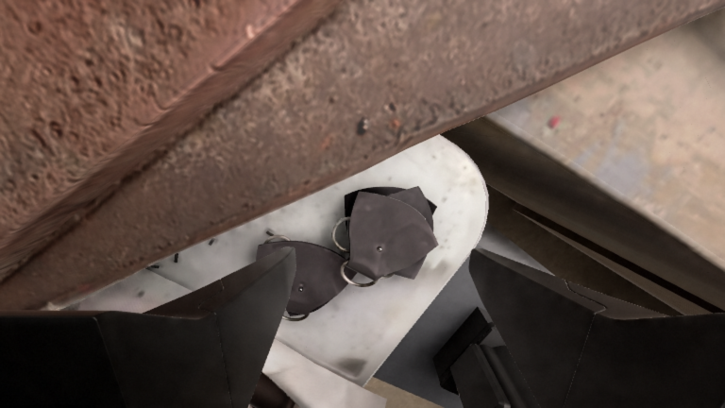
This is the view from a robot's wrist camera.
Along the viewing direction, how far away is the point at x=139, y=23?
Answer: It's roughly 0.084 meters from the lens.
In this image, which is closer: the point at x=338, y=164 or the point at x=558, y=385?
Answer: The point at x=558, y=385 is closer to the camera.
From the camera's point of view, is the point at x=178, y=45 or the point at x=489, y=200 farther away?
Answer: The farther one is the point at x=489, y=200.
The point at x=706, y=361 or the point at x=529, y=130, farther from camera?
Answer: The farther one is the point at x=529, y=130.
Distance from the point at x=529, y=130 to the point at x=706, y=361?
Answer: 0.121 meters or so.
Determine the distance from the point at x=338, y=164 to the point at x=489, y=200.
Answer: It comes to 0.962 meters.
